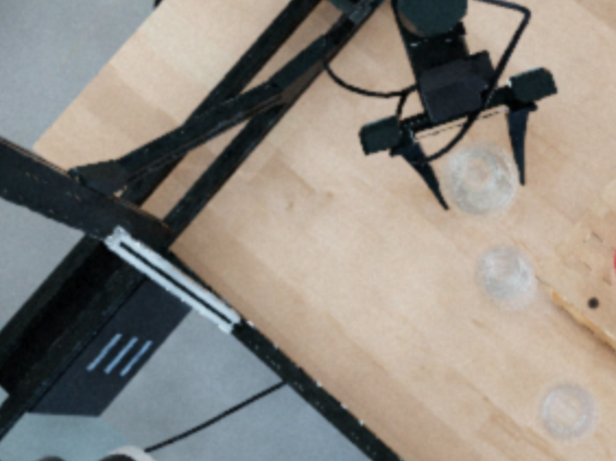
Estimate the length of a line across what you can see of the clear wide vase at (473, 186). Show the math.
True size ≈ 7.1 cm
Edge pixels: (452, 208), (507, 153)
Size in the image = sqrt((507 - 452)^2 + (208 - 153)^2) = 78 px
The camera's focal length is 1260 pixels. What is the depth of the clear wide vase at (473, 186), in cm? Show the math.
Depth = focal length * true size / size in the image = 1260 * 7.1 / 78 = 114.7 cm
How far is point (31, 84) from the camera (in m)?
2.212
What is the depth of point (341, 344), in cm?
129.0
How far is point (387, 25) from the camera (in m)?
1.360
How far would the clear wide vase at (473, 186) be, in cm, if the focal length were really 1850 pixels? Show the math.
Depth = focal length * true size / size in the image = 1850 * 7.1 / 78 = 168.4 cm
